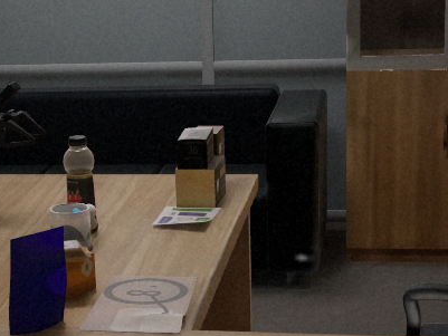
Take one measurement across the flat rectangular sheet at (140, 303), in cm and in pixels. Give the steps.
Actual size ≈ 18.8 cm
Opposite edges: (95, 303), (188, 305)
Size in the image = √((188 - 95)² + (305 - 303)²) = 93 px
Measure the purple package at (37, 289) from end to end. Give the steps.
Actual size ≈ 19.6 cm
Opposite edges: (37, 232), (37, 331)
Size in the image = 331 - 232 = 99 px
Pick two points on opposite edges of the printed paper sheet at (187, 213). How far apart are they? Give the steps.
Actual size ≈ 14.3 cm
Opposite edges: (158, 216), (217, 212)
Size in the image = √((217 - 158)² + (216 - 212)²) = 59 px
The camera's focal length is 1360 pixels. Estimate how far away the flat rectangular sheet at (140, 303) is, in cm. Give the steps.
Depth = focal length · actual size / size in the image = 1360 · 18.8 / 93 = 274.9 cm
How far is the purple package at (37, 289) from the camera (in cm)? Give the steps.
Depth = focal length · actual size / size in the image = 1360 · 19.6 / 99 = 269.3 cm
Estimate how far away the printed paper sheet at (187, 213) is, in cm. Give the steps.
Depth = focal length · actual size / size in the image = 1360 · 14.3 / 59 = 329.6 cm
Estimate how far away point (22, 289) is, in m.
2.529
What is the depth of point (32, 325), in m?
2.560
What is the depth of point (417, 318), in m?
3.108
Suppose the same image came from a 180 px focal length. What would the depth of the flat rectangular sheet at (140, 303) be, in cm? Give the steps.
Depth = focal length · actual size / size in the image = 180 · 18.8 / 93 = 36.4 cm
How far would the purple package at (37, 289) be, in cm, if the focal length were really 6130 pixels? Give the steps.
Depth = focal length · actual size / size in the image = 6130 · 19.6 / 99 = 1213.6 cm
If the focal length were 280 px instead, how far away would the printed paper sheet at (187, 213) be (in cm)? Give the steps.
Depth = focal length · actual size / size in the image = 280 · 14.3 / 59 = 67.9 cm
